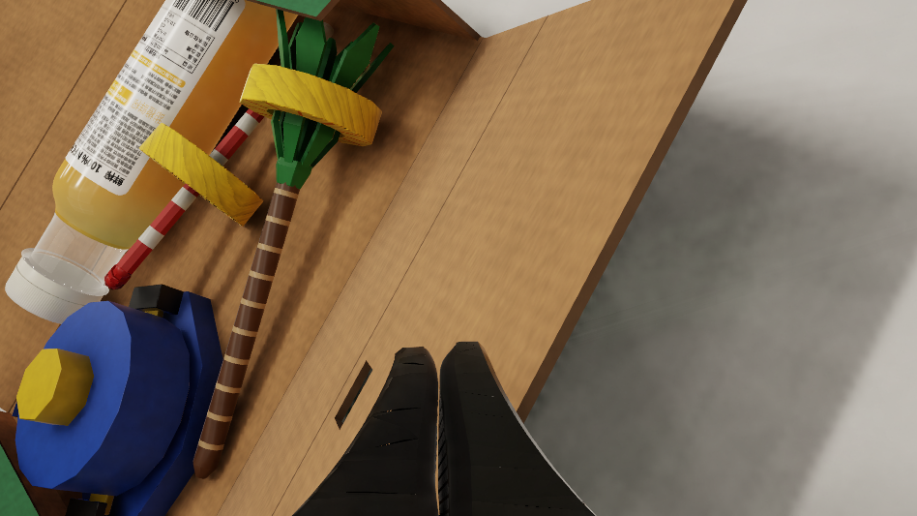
Which way is the white bottle cap seen at (38,291) from the fingertips, left or right, and how far?
From here, 0.178 m left.

gap between jaw tips and the ring seen at (300,87)?
0.182 m away.

Which way to the blue round toy seen at (131,389) from the tool tip, left or right?
Left, as far as I can tell.

quick check: the straw seen at (131,258) left or right of the tool tip
I'm going with left.

Work out how far the gripper fingertips are from the palm tree seen at (314,137).
Roughly 0.188 m.

Pixel (65,437) within 0.4 m of the fingers' ends?
yep

